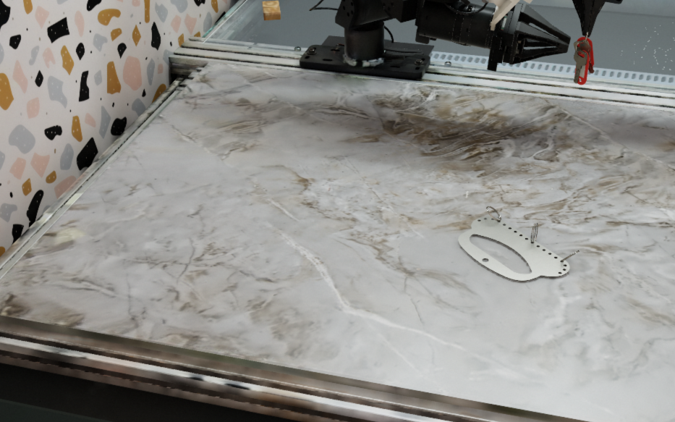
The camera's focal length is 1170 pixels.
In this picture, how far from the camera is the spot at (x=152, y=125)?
Estimated at 1.69 metres.
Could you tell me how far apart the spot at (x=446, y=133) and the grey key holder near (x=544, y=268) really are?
My estimate is 0.36 metres.
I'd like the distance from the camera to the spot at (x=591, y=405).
I'd say 1.15 metres.
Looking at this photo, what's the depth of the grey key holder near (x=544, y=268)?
I'd say 1.35 metres.
